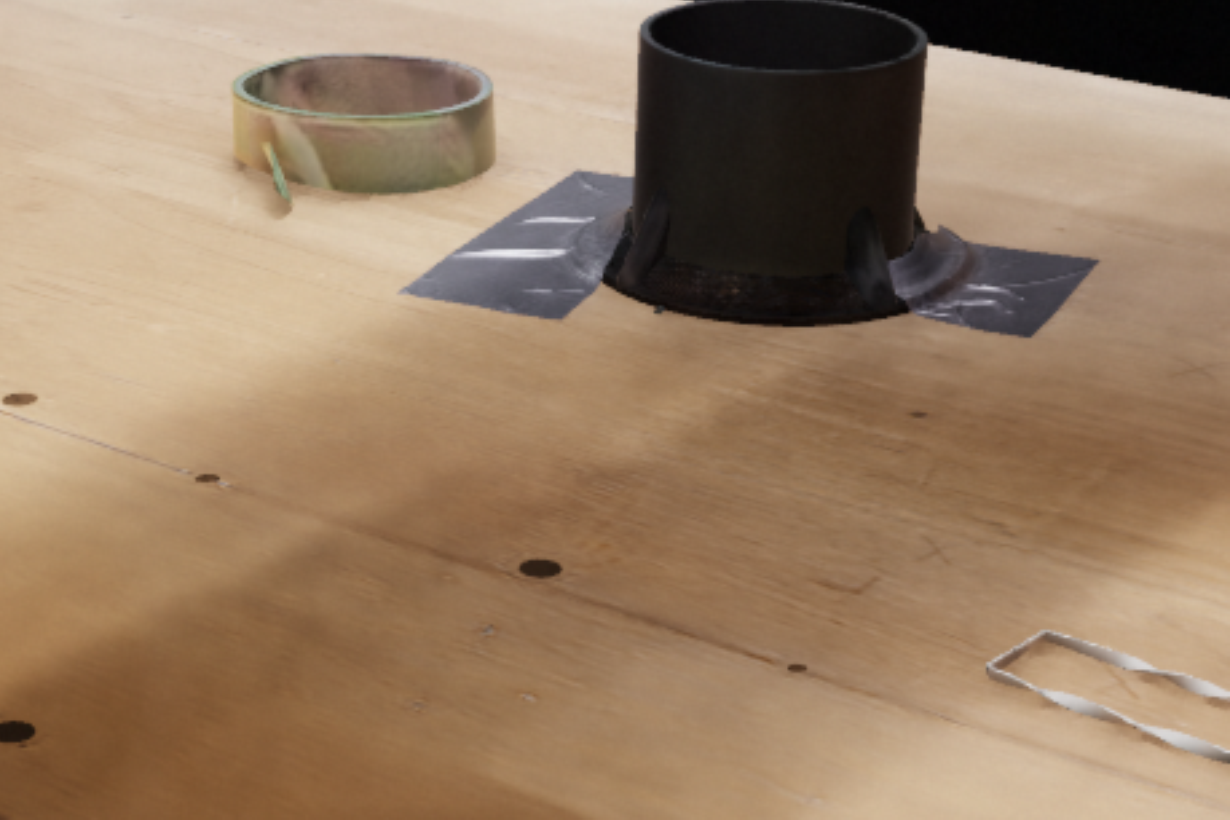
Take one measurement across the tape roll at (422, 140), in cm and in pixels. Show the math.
True size: about 8.1 cm
Edges: (233, 136), (495, 110)
Size in the image = sqrt((495 - 233)^2 + (136 - 110)^2) = 263 px
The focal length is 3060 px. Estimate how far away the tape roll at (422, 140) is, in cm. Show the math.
Depth = focal length * true size / size in the image = 3060 * 8.1 / 263 = 94.2 cm
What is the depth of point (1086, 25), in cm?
130.2
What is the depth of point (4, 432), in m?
0.75
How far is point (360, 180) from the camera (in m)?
0.92
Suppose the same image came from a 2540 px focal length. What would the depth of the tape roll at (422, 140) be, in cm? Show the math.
Depth = focal length * true size / size in the image = 2540 * 8.1 / 263 = 78.2 cm
